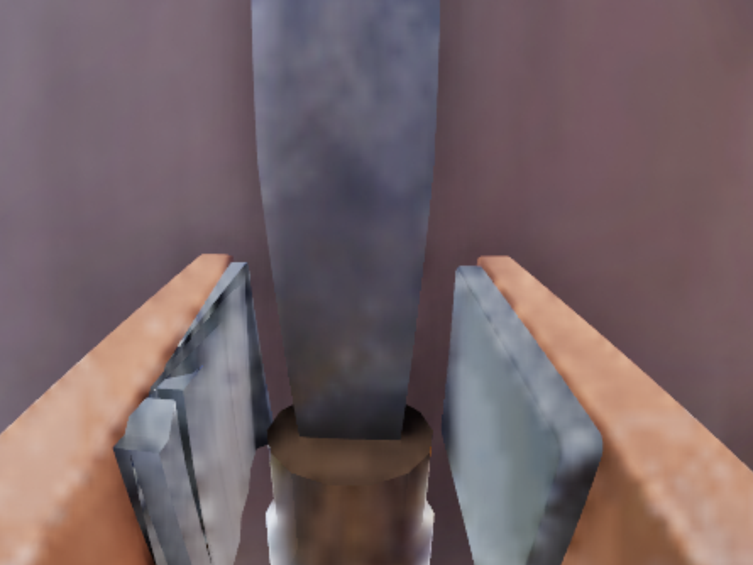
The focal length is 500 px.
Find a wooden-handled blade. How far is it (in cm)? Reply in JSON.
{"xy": [354, 241], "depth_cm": 5.5}
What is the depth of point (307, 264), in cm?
5.6
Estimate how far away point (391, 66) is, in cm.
5.1
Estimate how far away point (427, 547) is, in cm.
6.0
